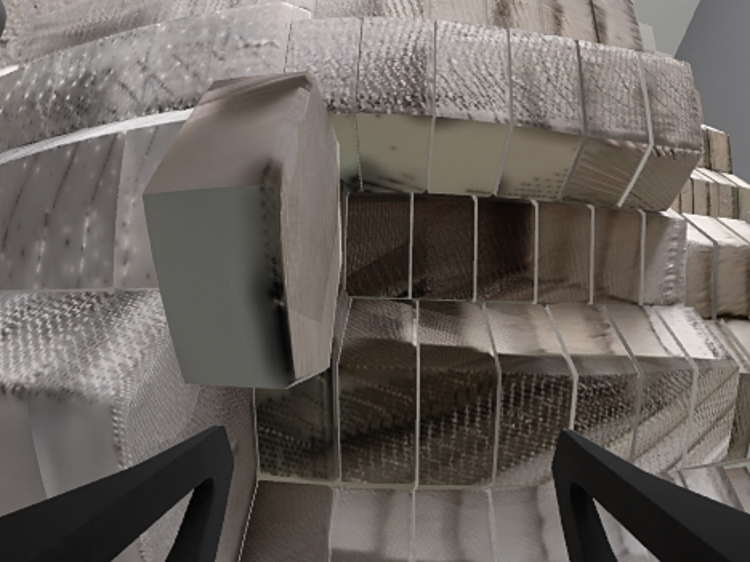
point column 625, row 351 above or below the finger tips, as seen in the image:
Above.
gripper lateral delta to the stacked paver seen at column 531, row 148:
12.9 cm right.
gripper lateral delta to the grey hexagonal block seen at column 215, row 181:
8.6 cm left.
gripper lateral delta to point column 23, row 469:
22.5 cm left.
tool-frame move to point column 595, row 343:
19.5 cm right, 12.8 cm down, 28.9 cm forward.
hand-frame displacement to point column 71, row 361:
19.0 cm left, 2.3 cm down, 8.7 cm forward.
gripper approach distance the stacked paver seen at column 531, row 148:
35.7 cm.
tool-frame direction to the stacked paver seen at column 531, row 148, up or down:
Up.
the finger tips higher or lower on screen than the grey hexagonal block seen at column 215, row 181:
Lower.
